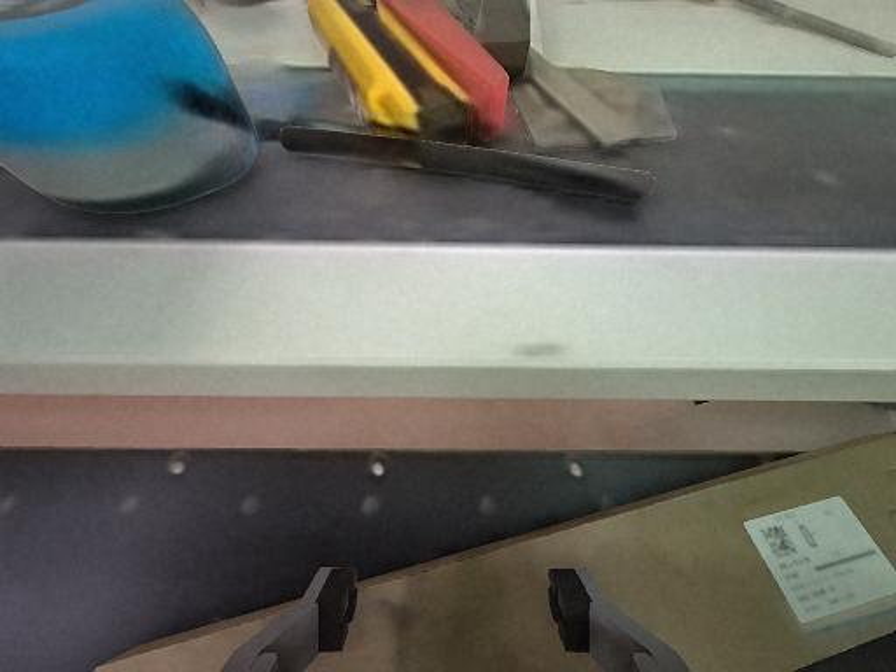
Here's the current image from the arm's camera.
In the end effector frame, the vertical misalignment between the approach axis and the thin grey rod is 10.6 inches up.
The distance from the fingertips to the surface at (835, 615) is 7.2 inches.
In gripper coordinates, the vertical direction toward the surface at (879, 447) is up.
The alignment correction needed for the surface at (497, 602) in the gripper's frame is 0.8 inches right and 0.9 inches down.
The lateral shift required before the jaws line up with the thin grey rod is 9.0 inches right.
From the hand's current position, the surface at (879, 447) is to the right.
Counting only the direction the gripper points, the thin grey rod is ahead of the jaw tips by 1.9 inches.
